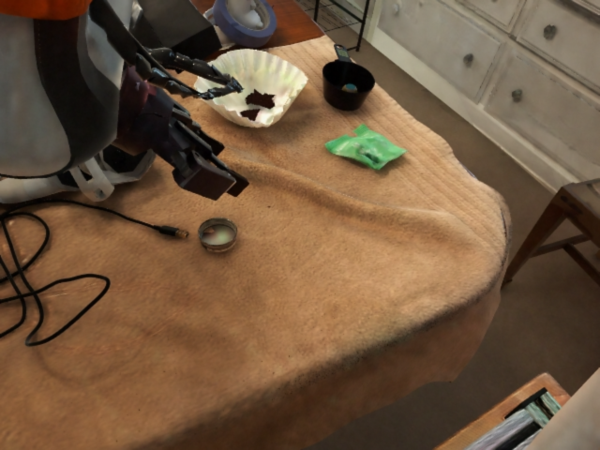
> What is the depth separation between the black cable at (172, 232) and the furniture at (414, 22), the farther of the two (millimeters)?
Close to 1580 mm.
> Would the chair at (581, 210) be farther from the viewpoint than the black measuring cup at (356, 77)? Answer yes or no.
Yes.
> Is the shallow round container at (223, 227) less than 300 mm out from the lens? Answer yes or no.
No.
